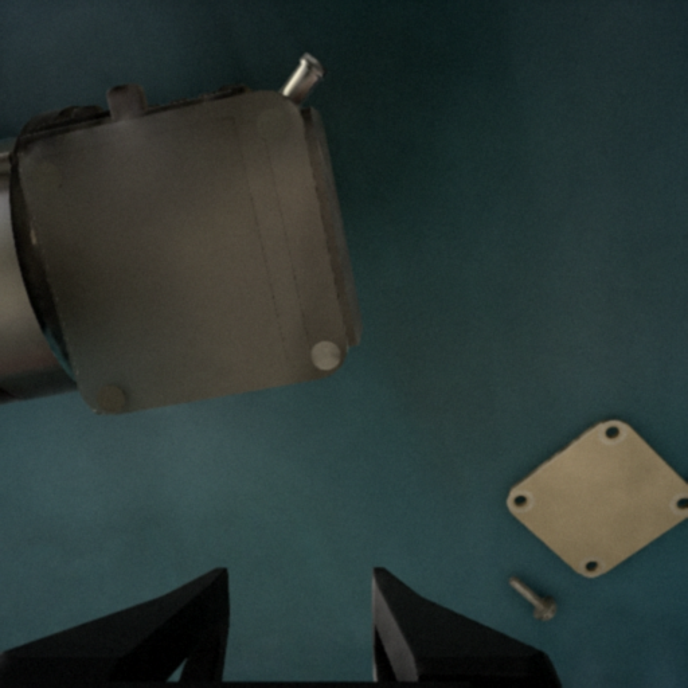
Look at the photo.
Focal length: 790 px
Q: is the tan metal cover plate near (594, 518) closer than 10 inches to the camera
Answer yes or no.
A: No.
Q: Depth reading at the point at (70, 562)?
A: Approx. 16.1 inches.
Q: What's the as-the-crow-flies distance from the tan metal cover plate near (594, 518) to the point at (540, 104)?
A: Approx. 7.8 inches.
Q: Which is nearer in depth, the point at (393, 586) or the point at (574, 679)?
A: The point at (393, 586).
